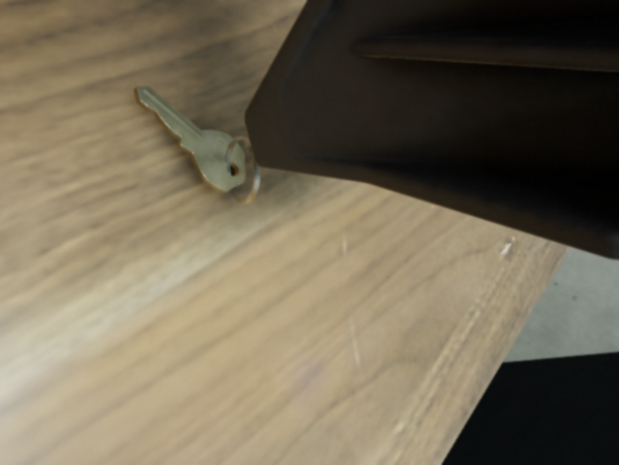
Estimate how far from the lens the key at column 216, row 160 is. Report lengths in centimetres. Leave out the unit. 17.3
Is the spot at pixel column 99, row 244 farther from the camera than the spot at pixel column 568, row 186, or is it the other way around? spot at pixel column 99, row 244
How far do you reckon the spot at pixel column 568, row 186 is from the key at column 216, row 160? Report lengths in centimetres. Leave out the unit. 11.0
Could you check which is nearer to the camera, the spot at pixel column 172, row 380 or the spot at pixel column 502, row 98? spot at pixel column 502, row 98
